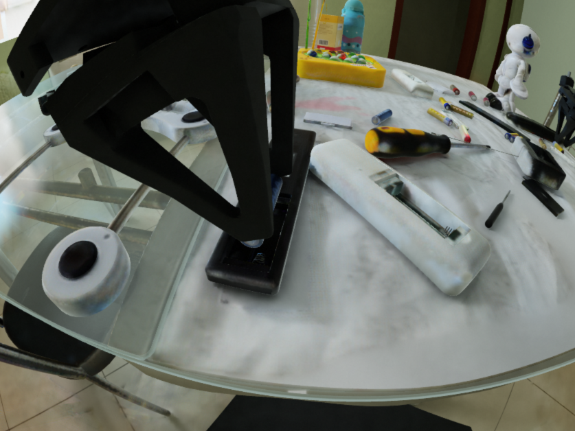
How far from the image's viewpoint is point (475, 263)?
11.4cm

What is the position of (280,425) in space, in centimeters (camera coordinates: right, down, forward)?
(-1.3, 43.5, 45.2)

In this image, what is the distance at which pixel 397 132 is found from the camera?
0.681ft

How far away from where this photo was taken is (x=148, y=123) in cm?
24.1

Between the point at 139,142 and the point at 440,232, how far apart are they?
0.152 m

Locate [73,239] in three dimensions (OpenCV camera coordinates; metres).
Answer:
(-0.114, 0.013, 0.115)

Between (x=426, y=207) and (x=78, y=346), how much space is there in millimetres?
552

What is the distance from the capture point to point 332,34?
1.806 ft

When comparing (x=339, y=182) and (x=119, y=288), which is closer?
(x=119, y=288)

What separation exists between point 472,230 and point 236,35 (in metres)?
0.149

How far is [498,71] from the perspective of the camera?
1.526 feet

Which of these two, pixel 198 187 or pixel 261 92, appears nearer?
pixel 261 92

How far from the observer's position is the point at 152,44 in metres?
0.043

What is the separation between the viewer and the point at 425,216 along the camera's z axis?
15.5 centimetres

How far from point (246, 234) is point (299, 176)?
0.280ft

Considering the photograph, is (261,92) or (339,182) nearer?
(261,92)

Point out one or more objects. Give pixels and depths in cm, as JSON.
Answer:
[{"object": "white robot toy", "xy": [516, 66], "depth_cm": 37.6}, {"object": "white remote", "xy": [432, 253], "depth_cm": 12.5}, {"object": "black handheld gadget", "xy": [543, 129], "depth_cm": 36.6}, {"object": "boxy electronic gadget", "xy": [554, 176], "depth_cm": 20.6}]

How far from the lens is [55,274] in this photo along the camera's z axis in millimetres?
98
